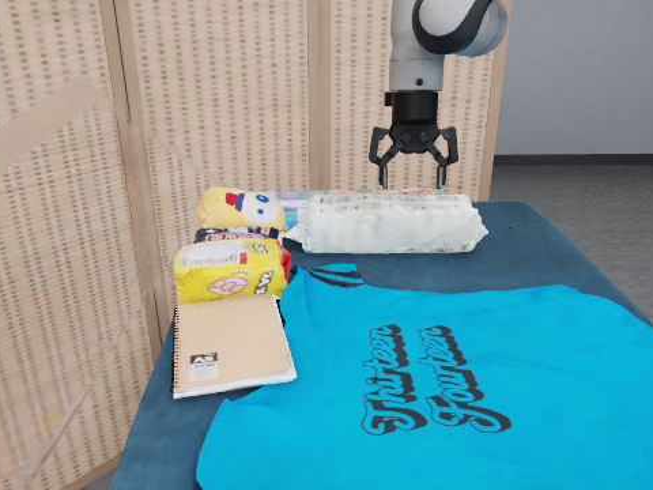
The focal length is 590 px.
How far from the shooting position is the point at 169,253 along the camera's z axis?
4.970 feet

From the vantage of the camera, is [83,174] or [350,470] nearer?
[350,470]

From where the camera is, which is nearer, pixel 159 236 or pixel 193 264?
pixel 193 264

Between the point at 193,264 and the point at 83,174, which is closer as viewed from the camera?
the point at 193,264

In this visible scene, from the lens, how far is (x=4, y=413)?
131.3 centimetres

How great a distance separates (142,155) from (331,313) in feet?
2.44

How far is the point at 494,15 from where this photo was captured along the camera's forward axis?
848mm

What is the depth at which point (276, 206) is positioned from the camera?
1.10 meters

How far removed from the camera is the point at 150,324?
154.9 cm

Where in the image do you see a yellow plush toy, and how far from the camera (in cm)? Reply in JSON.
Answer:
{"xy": [233, 206], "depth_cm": 106.5}

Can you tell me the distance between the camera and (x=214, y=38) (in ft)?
4.50

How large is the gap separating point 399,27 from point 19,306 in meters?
0.98

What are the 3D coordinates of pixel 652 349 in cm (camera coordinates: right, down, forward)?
(43.0, 13.7, 78.6)

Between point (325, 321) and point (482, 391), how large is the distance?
246 millimetres

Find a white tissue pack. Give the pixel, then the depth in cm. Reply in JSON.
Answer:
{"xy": [377, 234], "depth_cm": 107.2}

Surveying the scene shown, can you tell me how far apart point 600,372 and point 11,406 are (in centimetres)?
122.3

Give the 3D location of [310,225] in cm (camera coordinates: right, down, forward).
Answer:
(-2.8, -3.5, 105.3)

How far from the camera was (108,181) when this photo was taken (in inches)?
53.15

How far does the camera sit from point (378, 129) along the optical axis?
0.98m

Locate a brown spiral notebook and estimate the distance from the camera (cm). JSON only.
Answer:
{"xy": [238, 357], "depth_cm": 76.2}
